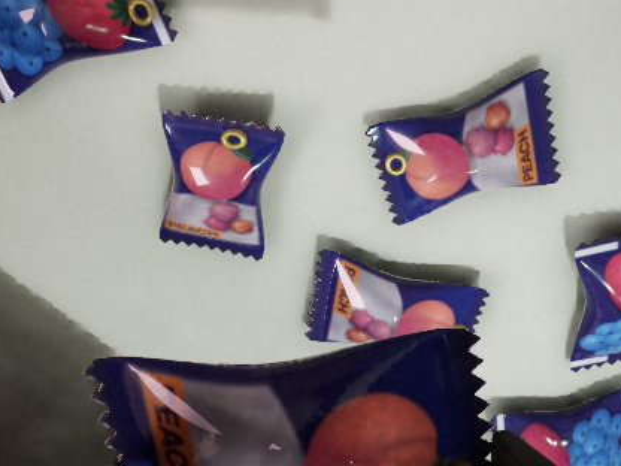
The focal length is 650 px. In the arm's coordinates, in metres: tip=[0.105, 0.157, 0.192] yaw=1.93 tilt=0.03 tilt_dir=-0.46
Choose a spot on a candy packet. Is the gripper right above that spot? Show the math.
Candy packet: at (88, 14)
Going straight down, the gripper lands at: (324, 205)
Gap right in the image ≈ -0.064 m
Gap up in the image ≈ 0.066 m
Image right, in the arm's axes = (cos(yaw), sin(yaw)) = (cos(1.93), sin(1.93)) = (-0.352, 0.936)
Image up, in the arm's axes = (-sin(yaw), cos(yaw)) = (-0.936, -0.352)
Move = gap right × image right + gap up × image up = -0.064 × (-0.352, 0.936) + 0.066 × (-0.936, -0.352) = (-0.039, -0.083) m
Goal = tip + move = (0.105, 0.157) + (-0.039, -0.083) = (0.066, 0.074) m
Distance to move = √((-0.039)² + (-0.083)²) = 0.092 m
Lined up (within 0.02 m)? 0.092 ≥ 0.02, so no
